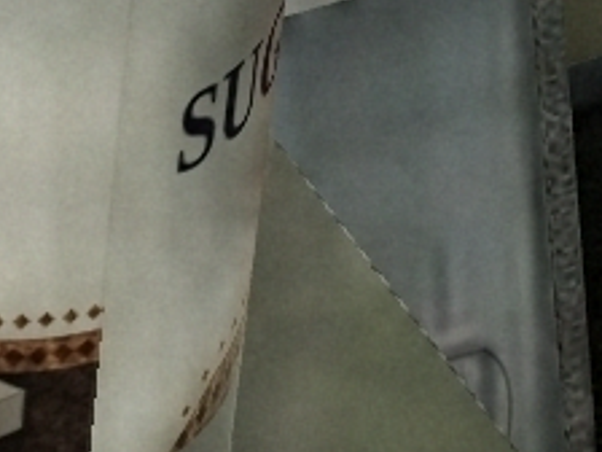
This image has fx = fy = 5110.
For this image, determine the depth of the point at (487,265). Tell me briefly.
4.2 feet.
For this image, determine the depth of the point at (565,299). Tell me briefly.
4.2 feet.
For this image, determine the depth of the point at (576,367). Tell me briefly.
4.2 feet.
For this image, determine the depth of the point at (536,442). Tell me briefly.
4.2 feet.
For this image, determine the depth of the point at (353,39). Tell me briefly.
4.0 feet.
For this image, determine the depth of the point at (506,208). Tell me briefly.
4.1 feet.
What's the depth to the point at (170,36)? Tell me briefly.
Depth: 2.1 feet.
